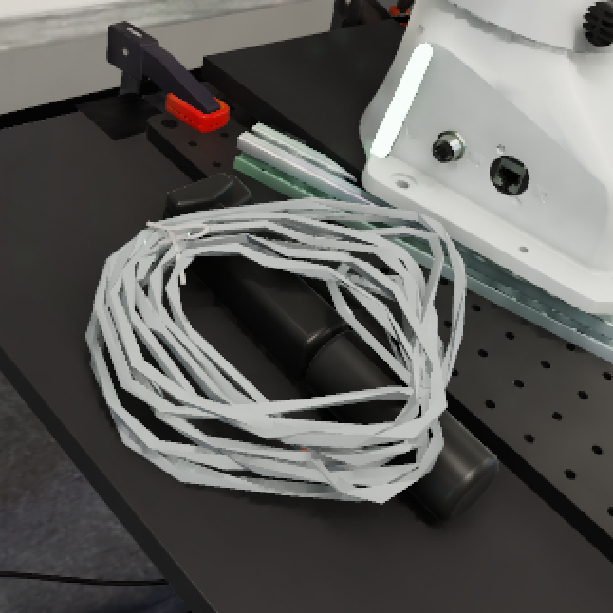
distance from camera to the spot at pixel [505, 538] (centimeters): 38
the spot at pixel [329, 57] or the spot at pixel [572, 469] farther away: spot at pixel [329, 57]
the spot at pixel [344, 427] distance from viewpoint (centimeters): 35
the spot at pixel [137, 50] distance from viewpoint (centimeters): 56
